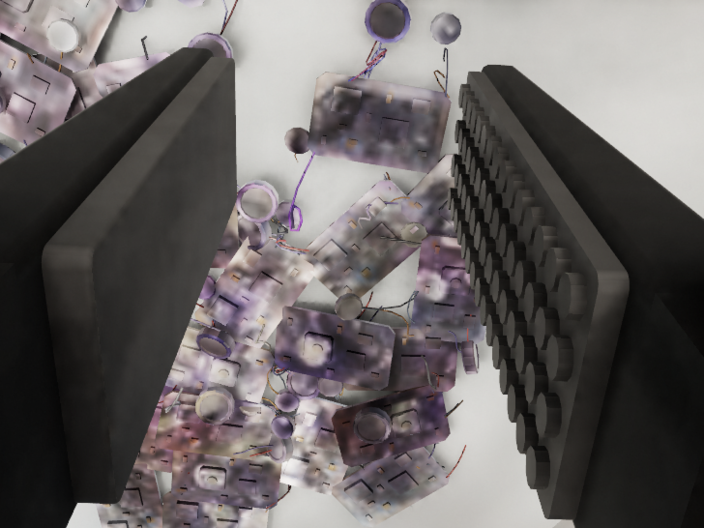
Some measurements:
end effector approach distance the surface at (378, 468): 3.5 cm
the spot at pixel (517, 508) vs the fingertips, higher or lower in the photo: lower
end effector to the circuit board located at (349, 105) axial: 3.6 cm
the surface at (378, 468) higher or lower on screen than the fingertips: lower
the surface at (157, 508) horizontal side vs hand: left
